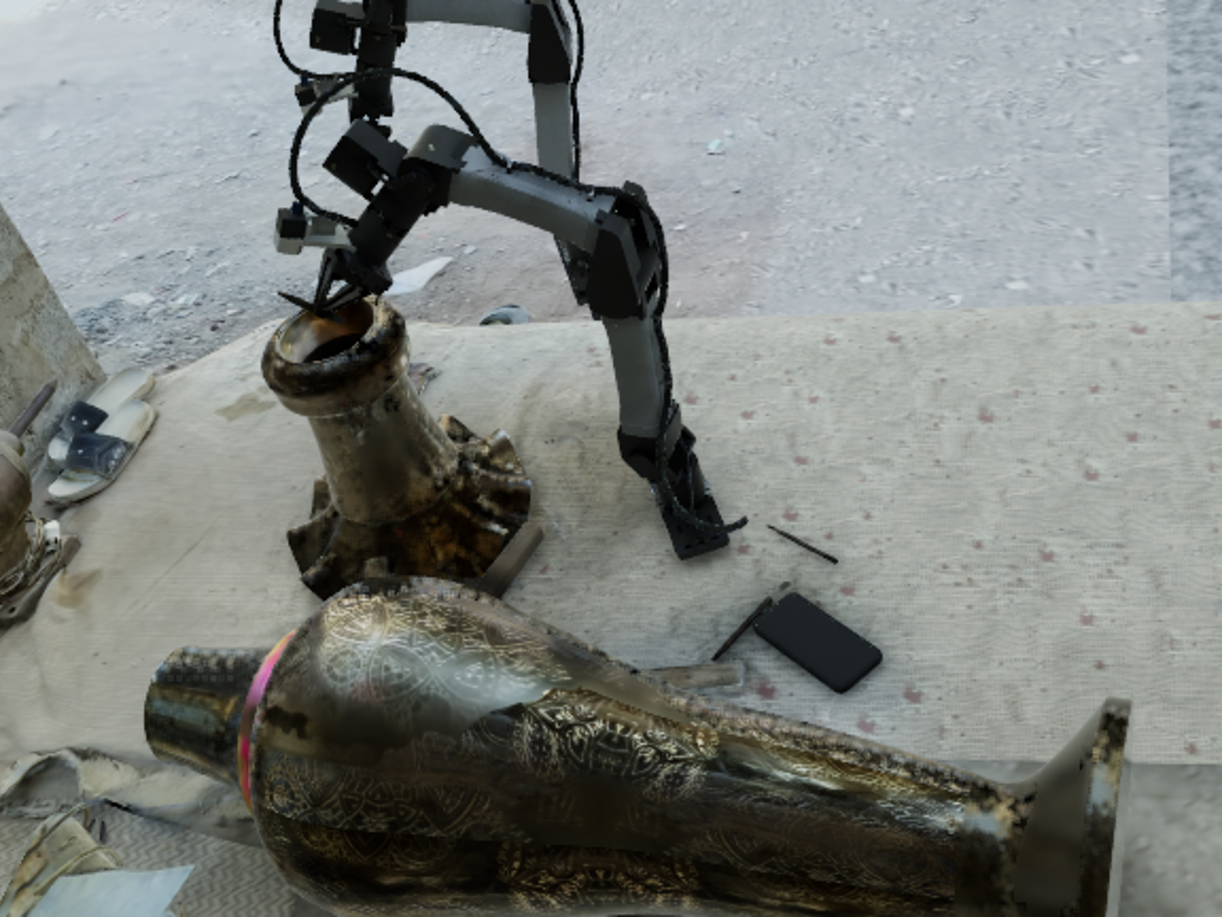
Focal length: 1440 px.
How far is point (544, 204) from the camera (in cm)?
159.0
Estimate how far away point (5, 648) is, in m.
2.08
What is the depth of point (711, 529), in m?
1.76
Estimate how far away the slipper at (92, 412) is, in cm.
254.3
